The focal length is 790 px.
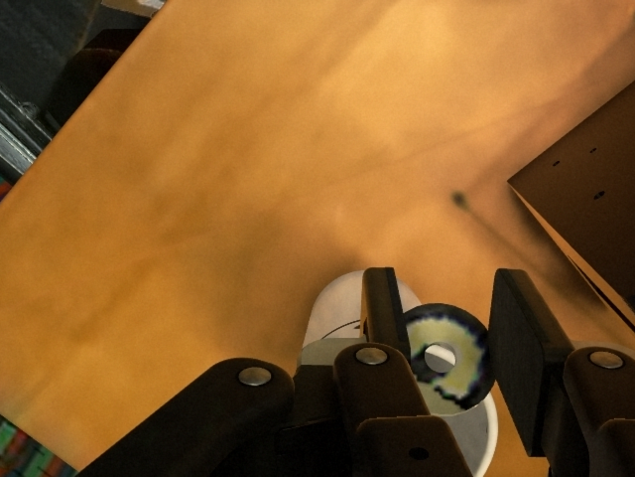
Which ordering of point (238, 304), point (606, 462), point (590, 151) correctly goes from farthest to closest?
point (238, 304) → point (590, 151) → point (606, 462)

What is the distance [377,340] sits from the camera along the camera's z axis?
0.443 ft

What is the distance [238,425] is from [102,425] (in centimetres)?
28.3

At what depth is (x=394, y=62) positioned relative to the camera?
0.319m

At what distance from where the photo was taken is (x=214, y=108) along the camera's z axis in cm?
32.4

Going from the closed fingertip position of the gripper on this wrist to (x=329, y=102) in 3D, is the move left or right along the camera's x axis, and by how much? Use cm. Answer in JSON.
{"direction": "left", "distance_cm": 2.2}

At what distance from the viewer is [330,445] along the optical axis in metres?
0.119

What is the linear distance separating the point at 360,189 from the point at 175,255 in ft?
0.282

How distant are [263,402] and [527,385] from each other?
2.14 inches

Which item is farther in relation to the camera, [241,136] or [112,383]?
[112,383]

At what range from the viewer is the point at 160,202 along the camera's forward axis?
1.103ft

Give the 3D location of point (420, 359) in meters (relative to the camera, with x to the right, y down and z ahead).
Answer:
(0.022, 0.026, 0.169)

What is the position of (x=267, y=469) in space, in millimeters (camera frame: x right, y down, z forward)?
(-7, 34, 117)

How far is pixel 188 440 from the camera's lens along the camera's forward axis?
0.102 meters

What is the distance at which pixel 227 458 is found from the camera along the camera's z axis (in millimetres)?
118

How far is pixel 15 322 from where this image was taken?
0.353 metres

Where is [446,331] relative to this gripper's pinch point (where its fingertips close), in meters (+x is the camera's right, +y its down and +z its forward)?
(0.002, 0.005, 0.002)

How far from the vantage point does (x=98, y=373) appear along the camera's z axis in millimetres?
361

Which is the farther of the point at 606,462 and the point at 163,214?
the point at 163,214

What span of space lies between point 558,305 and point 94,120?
0.216 m

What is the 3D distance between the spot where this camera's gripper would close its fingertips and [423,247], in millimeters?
174

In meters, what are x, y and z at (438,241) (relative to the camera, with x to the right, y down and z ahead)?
(0.052, 0.002, 0.342)

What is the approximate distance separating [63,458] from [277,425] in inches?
11.55

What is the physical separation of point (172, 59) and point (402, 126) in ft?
0.322

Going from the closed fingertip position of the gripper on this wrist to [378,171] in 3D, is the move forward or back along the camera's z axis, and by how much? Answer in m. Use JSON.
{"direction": "forward", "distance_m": 0.162}

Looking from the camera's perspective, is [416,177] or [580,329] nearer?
[416,177]

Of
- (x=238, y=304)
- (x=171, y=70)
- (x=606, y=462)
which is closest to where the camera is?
(x=606, y=462)
